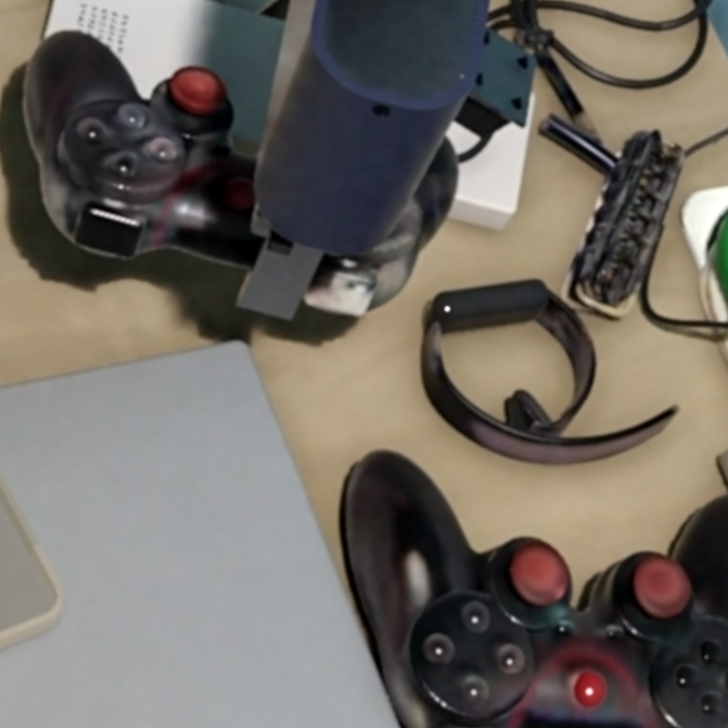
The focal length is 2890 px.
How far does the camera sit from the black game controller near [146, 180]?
0.942 metres

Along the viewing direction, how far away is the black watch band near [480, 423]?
1.034 metres

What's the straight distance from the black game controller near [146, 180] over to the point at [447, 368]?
0.168 metres

